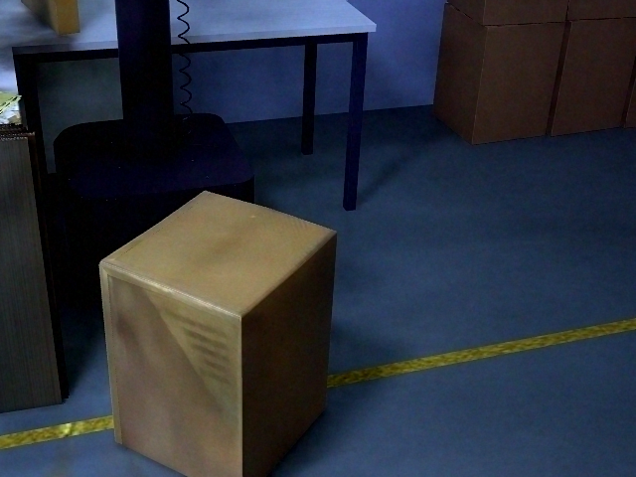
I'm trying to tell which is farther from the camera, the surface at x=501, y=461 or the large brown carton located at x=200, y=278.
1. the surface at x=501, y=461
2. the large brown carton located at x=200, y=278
1
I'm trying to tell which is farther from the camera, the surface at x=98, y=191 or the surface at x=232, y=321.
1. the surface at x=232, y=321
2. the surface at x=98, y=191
2
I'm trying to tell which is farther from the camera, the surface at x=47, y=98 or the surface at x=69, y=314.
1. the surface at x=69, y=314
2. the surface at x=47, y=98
2
